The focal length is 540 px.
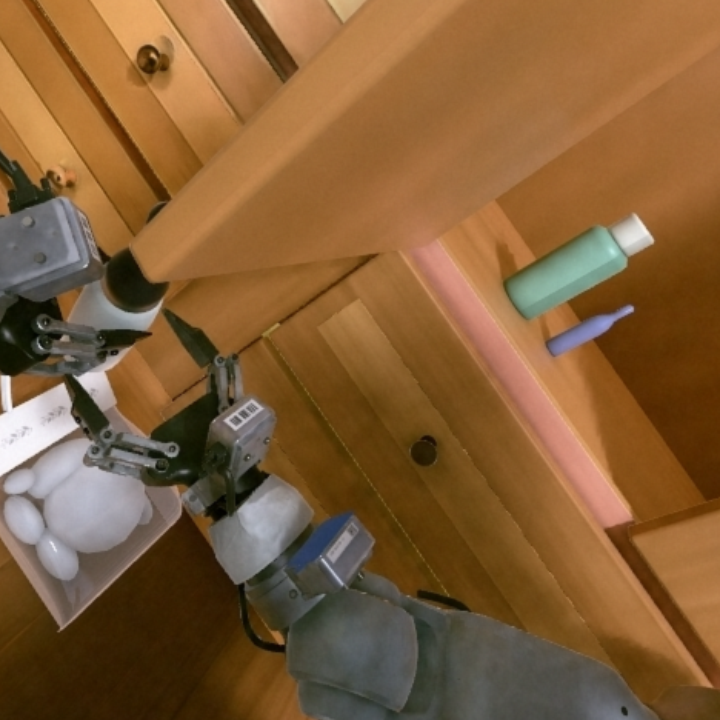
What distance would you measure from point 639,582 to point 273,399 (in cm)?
42.9

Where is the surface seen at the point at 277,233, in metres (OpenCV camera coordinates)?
(-0.038, -0.058, 0.238)

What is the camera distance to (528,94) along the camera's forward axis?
0.835ft

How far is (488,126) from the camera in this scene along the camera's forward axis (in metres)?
0.267

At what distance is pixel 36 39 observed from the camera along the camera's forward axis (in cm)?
58.7

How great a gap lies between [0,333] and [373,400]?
1.302 ft

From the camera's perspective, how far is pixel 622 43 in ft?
0.863

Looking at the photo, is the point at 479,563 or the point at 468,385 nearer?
the point at 468,385

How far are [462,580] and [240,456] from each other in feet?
1.320

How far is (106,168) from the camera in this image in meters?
0.619

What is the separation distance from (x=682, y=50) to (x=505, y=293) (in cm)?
37.5

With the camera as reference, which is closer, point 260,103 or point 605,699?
point 605,699

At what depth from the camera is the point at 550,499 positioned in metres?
0.585

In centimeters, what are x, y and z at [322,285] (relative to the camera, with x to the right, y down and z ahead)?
(-4.4, -8.6, 60.5)

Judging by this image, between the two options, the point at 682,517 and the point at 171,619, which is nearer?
the point at 682,517

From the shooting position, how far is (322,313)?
1.947ft

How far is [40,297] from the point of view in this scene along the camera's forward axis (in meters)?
0.268

